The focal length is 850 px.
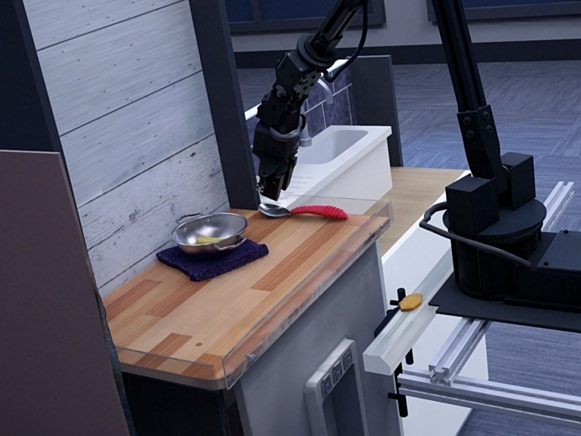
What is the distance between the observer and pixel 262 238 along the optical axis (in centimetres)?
112.4

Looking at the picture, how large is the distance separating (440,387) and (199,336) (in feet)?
0.874

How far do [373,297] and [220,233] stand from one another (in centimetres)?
22.3

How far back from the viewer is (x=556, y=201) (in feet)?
3.530

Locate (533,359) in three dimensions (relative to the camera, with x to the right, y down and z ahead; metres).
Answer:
(0.520, 0.303, 1.816)

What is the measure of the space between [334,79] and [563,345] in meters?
1.139

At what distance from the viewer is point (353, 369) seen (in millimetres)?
1085

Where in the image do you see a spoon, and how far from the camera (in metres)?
(329, 212), 1.136 metres

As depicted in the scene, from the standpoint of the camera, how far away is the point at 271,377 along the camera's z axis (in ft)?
3.073

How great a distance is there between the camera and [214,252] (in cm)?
104.1

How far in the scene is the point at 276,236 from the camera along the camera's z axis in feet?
3.676

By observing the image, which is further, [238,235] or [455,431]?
[455,431]

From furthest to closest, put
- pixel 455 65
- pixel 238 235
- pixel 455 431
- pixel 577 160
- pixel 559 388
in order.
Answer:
pixel 577 160
pixel 559 388
pixel 455 431
pixel 238 235
pixel 455 65

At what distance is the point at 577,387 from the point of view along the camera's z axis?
1706mm

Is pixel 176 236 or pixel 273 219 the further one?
pixel 273 219

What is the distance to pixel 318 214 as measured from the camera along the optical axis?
114.3 centimetres

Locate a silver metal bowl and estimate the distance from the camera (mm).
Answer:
[192,227], 1108 mm

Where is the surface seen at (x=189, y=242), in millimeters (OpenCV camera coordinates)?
(-130, 31, 1097)

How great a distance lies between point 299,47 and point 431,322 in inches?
25.43
